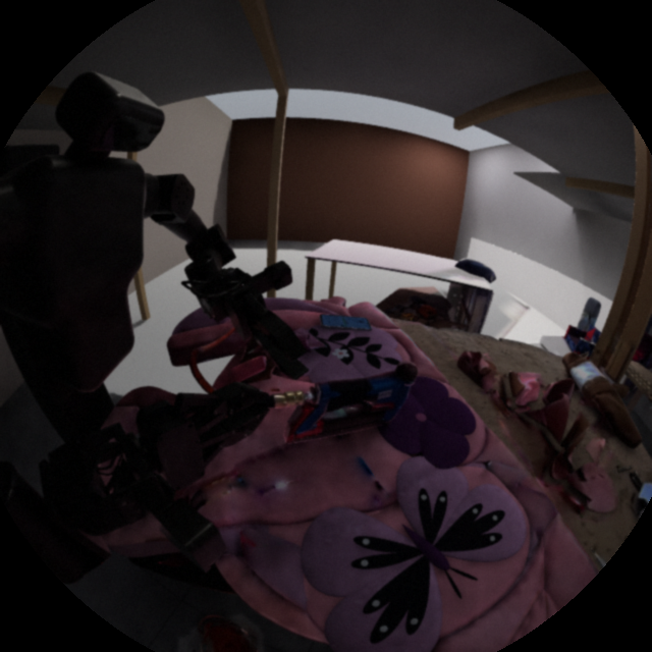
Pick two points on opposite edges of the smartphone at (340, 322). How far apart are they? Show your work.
Real size ~ 16.7 cm
Opposite edges: (319, 321), (370, 324)
Apparent size = sqrt((370 - 319)**2 + (324 - 321)**2) = 51 px
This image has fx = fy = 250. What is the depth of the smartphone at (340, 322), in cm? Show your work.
Depth = focal length * real size / apparent size = 250 * 16.7 / 51 = 81.9 cm
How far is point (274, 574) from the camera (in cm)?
20.4
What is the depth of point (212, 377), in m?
2.047
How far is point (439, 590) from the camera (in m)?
0.180
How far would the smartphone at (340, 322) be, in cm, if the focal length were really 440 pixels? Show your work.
Depth = focal length * real size / apparent size = 440 * 16.7 / 51 = 144.1 cm
